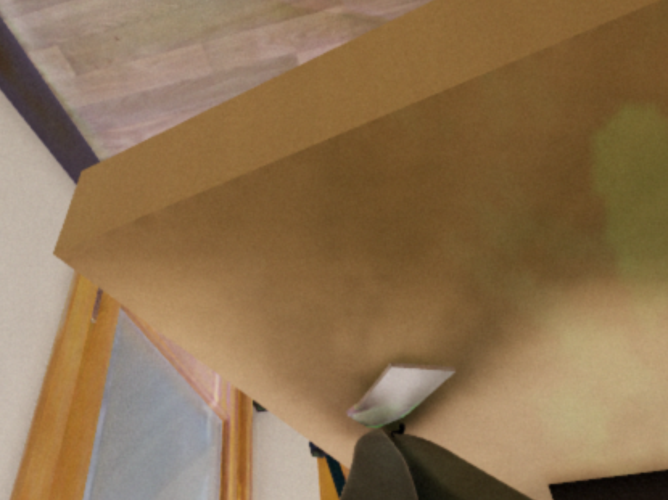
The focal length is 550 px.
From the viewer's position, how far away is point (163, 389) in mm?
1284

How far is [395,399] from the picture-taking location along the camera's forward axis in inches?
5.21

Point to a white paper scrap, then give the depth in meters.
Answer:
(375, 405), 0.135 meters

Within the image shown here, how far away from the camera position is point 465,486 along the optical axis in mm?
118

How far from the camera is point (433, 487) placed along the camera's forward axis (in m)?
0.120

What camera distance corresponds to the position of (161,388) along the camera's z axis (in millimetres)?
1277
